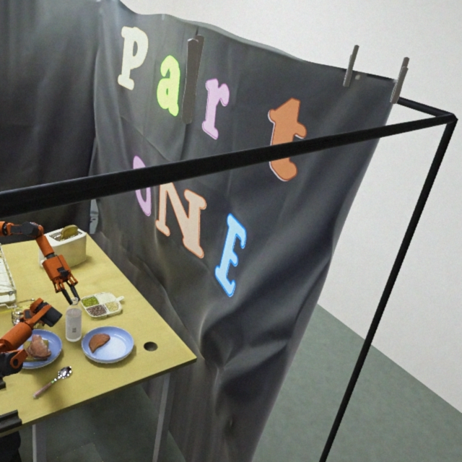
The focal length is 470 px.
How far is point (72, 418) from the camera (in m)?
2.526
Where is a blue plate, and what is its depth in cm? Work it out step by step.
Pixel: (115, 348)
Edge pixels: (81, 344), (133, 344)
Apparent size = 133 - 81 = 52 px
Actual size ≈ 21.0 cm
Depth = focal length · actual size / apparent size = 470 · 21.0 / 52 = 189.8 cm
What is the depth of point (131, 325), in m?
2.145
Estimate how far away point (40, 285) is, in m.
2.289
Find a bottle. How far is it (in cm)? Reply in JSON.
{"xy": [73, 320], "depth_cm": 192.0}
